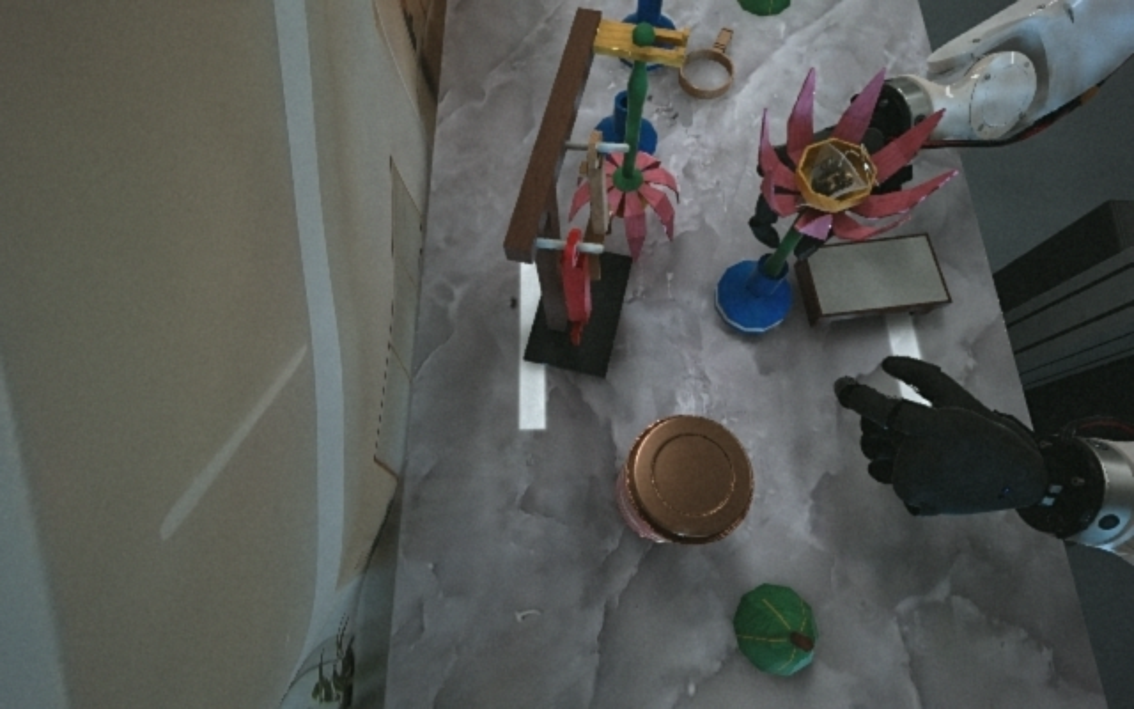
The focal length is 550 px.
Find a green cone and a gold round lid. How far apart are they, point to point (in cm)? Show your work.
Green cone: at (766, 619), depth ≈ 52.3 cm
Gold round lid: at (714, 468), depth ≈ 41.8 cm
Offset in the image plane ≈ 18.3 cm
Depth offset = 52.3 − 41.8 = 10.5 cm
Distance = √(offset in the image plane² + depth offset²) = √(18.3² + 10.5²) = 21.1 cm
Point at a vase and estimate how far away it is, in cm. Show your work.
Location: (755, 295)
Opposite edges: (714, 293), (792, 293)
Size in the image = 792 − 714 = 78 px
Physical size ≈ 8.7 cm
Depth = focal length × physical size / size in the image = 550 × 8.7 / 78 = 61.3 cm
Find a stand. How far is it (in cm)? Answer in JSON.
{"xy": [553, 321], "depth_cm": 62.9}
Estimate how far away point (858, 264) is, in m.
0.633
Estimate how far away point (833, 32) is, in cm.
79.2
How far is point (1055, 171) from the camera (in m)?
1.550
